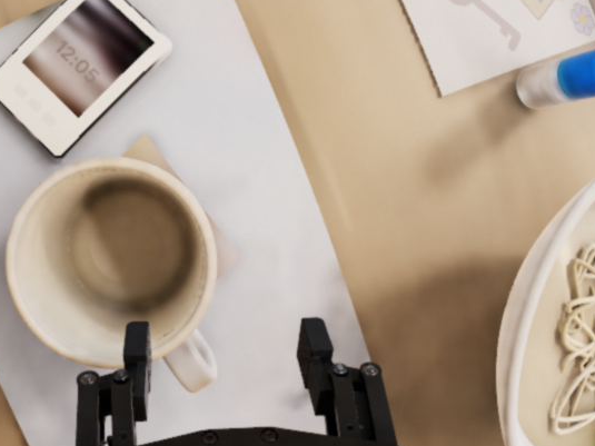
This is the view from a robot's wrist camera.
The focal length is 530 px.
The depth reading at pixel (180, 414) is 28.7 cm.
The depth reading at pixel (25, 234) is 19.8 cm.
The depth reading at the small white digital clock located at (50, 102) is 25.4 cm.
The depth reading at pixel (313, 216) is 29.6 cm.
